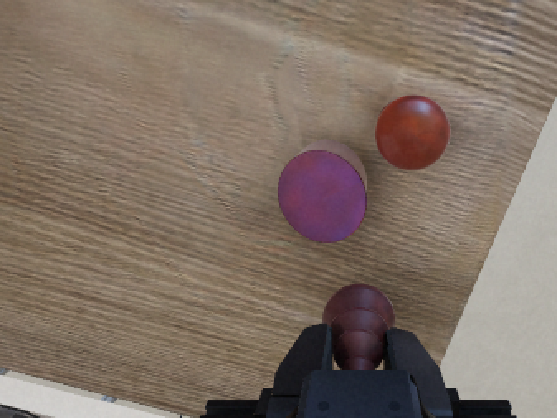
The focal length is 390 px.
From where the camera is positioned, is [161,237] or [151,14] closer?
[151,14]

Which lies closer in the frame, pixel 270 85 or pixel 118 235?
pixel 270 85

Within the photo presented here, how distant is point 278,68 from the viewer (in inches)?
7.51

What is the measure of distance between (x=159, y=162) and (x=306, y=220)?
9.3 cm

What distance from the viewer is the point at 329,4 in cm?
17.7

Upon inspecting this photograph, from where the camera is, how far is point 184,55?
20.0cm

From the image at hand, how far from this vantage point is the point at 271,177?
208 millimetres

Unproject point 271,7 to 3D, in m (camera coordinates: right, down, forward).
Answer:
(-0.001, -0.095, 0.184)

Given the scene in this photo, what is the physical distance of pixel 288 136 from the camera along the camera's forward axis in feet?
0.65

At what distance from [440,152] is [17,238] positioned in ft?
0.76

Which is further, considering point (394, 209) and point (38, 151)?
point (38, 151)

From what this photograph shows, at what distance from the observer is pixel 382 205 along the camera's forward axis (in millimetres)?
198

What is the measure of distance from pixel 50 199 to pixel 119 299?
6.6 centimetres

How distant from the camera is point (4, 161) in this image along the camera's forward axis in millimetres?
237

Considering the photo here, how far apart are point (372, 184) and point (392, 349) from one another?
85 mm

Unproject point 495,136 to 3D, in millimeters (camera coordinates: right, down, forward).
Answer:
(109, -37, 175)

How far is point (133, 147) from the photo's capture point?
22.0 cm

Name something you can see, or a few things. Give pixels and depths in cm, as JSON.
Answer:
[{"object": "maroon tree-shaped cone", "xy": [364, 344], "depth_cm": 15.2}, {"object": "red knob-headed peg", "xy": [414, 131], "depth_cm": 13.1}, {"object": "purple-topped cylinder", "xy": [326, 215], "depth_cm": 16.6}]
